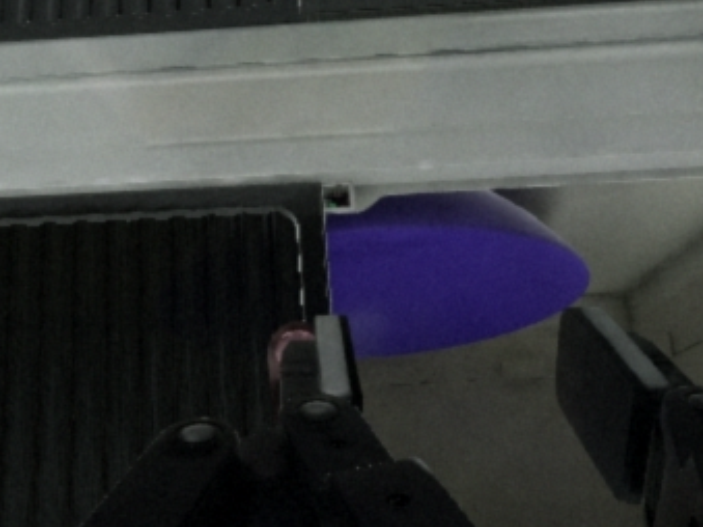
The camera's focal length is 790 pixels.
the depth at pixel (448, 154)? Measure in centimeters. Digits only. 28.5
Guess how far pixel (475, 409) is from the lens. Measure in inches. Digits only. 21.4
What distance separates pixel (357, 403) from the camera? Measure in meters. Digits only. 0.128
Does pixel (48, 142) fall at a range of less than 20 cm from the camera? No
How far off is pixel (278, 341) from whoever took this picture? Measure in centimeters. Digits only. 25.5
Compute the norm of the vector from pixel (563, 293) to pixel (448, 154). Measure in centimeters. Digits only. 13.8
